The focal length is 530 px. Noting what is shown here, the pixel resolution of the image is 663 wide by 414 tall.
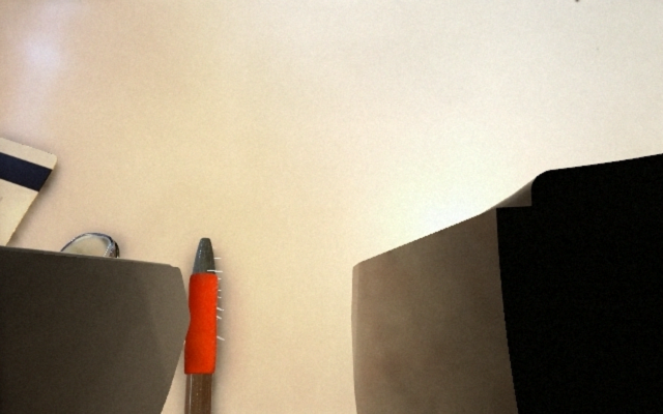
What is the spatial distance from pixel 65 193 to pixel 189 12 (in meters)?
0.108

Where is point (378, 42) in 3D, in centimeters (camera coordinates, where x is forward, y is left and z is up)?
(24.6, -2.2, 7.7)

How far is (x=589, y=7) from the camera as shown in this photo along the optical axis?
0.236 meters

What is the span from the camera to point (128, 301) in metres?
0.061

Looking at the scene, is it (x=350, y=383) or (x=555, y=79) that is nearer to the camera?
(x=350, y=383)

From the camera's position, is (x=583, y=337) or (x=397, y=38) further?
(x=397, y=38)

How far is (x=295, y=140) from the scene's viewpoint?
0.773 ft

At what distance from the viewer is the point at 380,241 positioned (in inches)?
8.48

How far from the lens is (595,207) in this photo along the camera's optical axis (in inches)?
0.85

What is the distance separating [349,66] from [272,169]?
0.060m

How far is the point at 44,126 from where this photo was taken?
257mm

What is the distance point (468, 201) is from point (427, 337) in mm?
195

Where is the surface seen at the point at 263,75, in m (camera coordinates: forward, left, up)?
(0.249, 0.032, 0.062)

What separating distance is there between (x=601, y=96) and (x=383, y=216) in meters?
0.105

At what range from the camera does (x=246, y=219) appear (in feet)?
0.744

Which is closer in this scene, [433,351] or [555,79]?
[433,351]

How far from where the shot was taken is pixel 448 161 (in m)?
0.222

